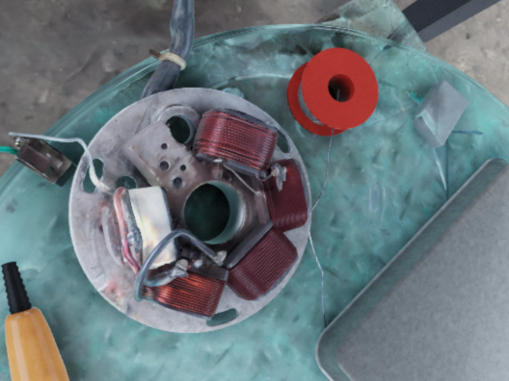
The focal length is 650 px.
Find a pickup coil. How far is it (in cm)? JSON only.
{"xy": [36, 156], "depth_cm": 29.7}
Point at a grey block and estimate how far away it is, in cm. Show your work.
Position in the image: (438, 101)
Edges: (423, 138), (453, 87)
Apparent size = sqrt((453 - 423)^2 + (138 - 87)^2) = 59 px
Physical size ≈ 3.7 cm
Distance from the camera = focal length * physical size / apparent size = 650 * 3.7 / 59 = 40.8 cm
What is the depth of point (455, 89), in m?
0.410
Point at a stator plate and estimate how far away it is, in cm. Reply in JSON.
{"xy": [177, 276], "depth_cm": 29.8}
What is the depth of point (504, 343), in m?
0.403
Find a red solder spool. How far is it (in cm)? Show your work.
Position in the image: (351, 82)
Edges: (291, 112), (372, 72)
Apparent size = sqrt((372 - 291)^2 + (112 - 72)^2) = 90 px
Physical size ≈ 5.2 cm
Distance from the camera = focal length * physical size / apparent size = 650 * 5.2 / 90 = 37.6 cm
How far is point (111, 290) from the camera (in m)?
0.318
